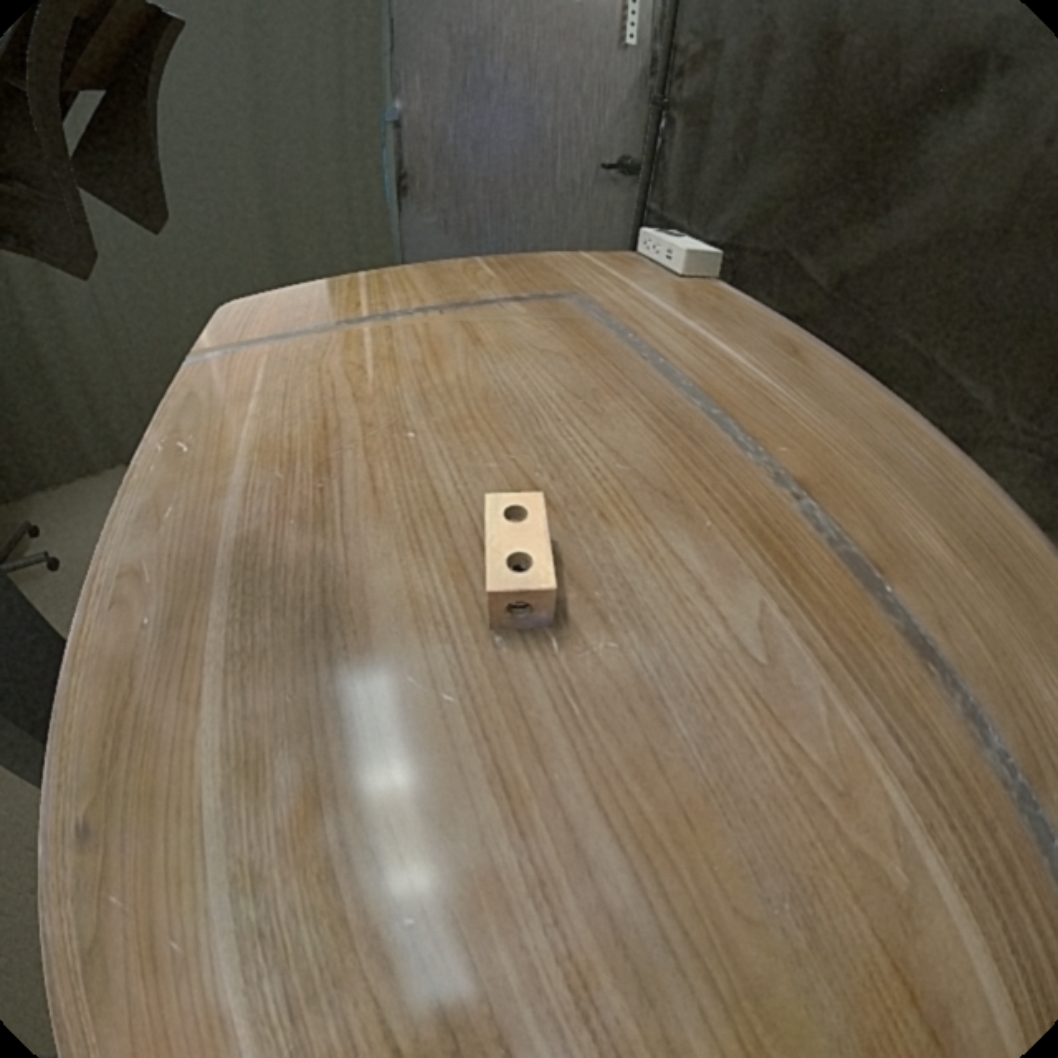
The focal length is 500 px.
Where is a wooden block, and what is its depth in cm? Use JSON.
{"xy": [514, 586], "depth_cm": 20.5}
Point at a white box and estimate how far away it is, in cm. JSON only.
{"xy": [662, 248], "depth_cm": 65.7}
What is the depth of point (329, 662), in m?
0.208
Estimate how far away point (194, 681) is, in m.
0.193
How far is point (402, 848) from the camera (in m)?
0.153
